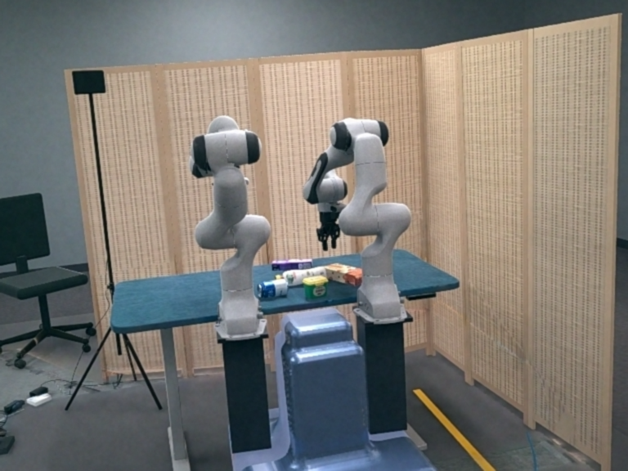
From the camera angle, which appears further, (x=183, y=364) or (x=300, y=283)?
(x=183, y=364)

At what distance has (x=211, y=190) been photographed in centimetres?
378.0

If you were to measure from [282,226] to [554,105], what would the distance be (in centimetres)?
161.7

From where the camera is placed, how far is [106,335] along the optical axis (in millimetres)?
3570

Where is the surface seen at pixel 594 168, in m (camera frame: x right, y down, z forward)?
(1.031, -0.248, 2.564)

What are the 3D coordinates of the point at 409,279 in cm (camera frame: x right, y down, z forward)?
(40.1, 18.4, 294.1)

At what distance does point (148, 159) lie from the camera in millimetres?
3734

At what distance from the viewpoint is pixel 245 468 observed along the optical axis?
2372 millimetres

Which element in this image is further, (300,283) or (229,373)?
(300,283)

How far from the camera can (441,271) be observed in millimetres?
3026

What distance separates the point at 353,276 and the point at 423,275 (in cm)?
32.6

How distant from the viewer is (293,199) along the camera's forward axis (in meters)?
3.772

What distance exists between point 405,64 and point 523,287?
1391 millimetres

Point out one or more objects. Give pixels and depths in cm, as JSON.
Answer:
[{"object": "lamp stand", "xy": [80, 82], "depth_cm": 331.0}, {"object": "green yellow lidded tub", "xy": [317, 288], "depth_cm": 273.2}, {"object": "purple box", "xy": [304, 264], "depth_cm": 320.9}]

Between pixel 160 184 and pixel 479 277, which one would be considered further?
pixel 160 184

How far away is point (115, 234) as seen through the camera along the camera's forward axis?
3796 mm

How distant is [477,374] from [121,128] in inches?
88.61

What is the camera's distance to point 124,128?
3694 millimetres
